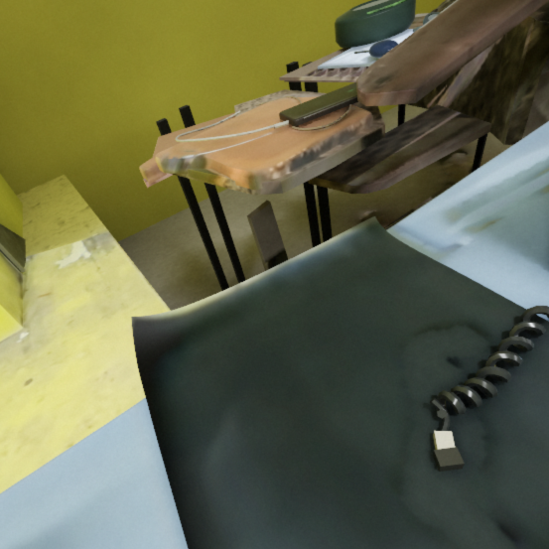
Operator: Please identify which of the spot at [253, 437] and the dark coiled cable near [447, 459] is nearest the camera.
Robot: dark coiled cable near [447, 459]
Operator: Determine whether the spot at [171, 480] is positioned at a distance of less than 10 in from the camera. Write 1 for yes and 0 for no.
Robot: 1
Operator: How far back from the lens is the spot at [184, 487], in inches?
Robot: 7.5
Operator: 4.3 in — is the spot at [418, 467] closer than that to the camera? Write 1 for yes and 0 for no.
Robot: 0
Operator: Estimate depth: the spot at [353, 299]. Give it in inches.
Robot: 12.2
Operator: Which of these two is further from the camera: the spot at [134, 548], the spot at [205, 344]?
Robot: spot at [205, 344]
